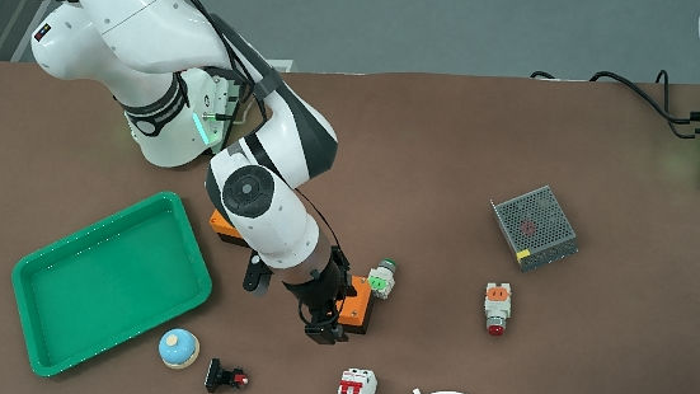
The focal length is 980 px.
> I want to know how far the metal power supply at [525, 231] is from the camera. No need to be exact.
Seen from the camera, the metal power supply at [525, 231] lies at a depth of 1.6 meters.
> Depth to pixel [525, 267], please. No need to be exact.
From where the picture was taken, pixel [525, 267] is about 1.6 meters away.
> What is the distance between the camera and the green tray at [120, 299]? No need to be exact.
The range from the camera to the green tray at [120, 299] is 1.7 meters.
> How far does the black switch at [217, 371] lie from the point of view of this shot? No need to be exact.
The camera sees the black switch at [217, 371] at a depth of 1.6 meters.
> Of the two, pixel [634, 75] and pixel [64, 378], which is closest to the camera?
In this photo, of pixel [634, 75] and pixel [64, 378], the one closer to the camera is pixel [64, 378].
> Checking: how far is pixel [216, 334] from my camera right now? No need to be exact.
The camera is separated from pixel [216, 334] by 1.6 meters.
